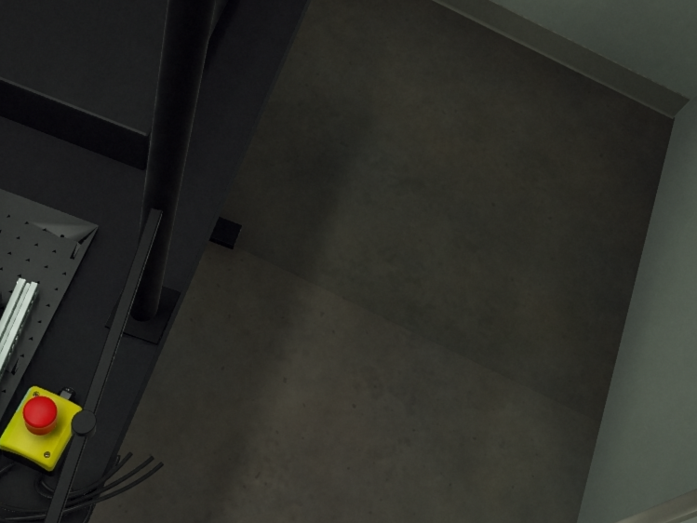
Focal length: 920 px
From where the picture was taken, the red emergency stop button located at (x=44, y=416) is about 1.04 metres away.
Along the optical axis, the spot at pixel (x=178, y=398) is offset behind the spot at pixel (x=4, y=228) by 0.83 metres.
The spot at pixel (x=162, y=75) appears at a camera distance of 0.79 metres.
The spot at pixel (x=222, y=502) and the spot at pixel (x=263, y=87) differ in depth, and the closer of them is the spot at pixel (x=263, y=87).
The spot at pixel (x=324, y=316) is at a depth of 2.25 metres.
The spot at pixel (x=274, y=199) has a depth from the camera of 2.37 metres.
